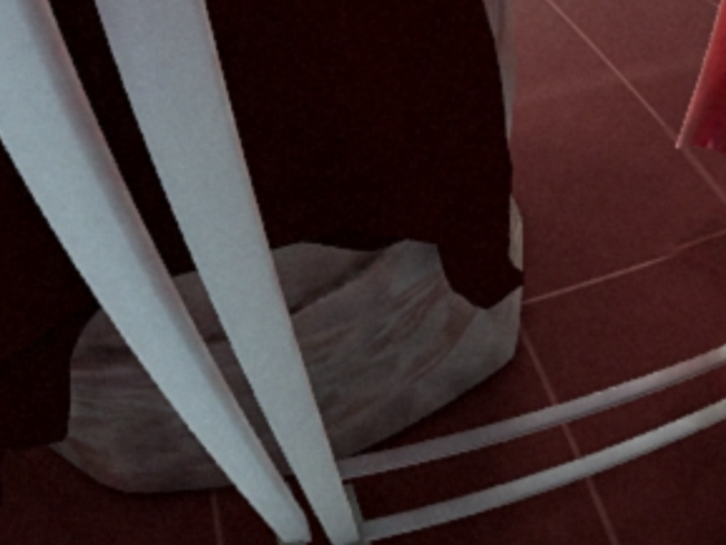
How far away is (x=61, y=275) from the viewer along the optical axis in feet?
0.94

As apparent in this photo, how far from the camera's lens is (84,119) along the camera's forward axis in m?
0.18

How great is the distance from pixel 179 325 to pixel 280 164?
87 mm

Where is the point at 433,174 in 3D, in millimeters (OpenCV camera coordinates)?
(39, -53, 341)

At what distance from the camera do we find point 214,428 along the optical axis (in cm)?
34.4

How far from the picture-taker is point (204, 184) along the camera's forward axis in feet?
0.61

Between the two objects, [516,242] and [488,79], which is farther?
[516,242]

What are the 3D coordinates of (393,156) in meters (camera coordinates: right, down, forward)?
(0.015, -0.059, 0.316)

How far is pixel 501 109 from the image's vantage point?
1.084 feet

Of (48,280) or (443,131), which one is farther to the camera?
(443,131)

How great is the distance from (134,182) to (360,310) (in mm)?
260

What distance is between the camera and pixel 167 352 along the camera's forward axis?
0.905 ft

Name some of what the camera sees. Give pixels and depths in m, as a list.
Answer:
- white rack rails (636, 443): 0.565 m

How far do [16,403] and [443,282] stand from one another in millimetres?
420

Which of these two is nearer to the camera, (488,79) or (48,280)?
(48,280)

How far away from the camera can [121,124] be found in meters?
0.24

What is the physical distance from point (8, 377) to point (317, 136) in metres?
0.24

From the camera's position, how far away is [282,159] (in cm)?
28.8
